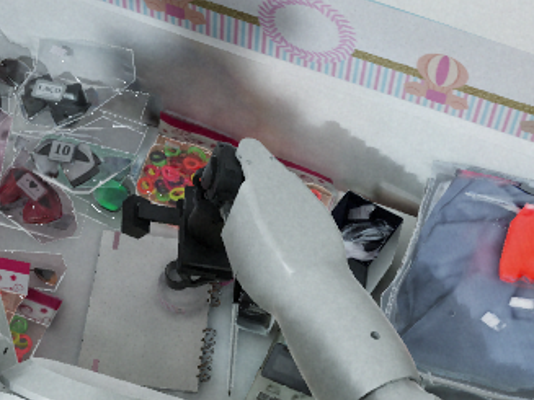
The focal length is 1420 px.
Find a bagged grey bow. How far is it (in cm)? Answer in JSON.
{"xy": [80, 167], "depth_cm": 176.3}
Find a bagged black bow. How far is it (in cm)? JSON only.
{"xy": [66, 84], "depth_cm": 179.5}
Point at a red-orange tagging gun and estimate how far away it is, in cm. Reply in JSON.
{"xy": [518, 250], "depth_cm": 164.2}
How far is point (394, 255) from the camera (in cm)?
183.2
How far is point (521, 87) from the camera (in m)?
1.592
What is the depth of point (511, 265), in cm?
163.4
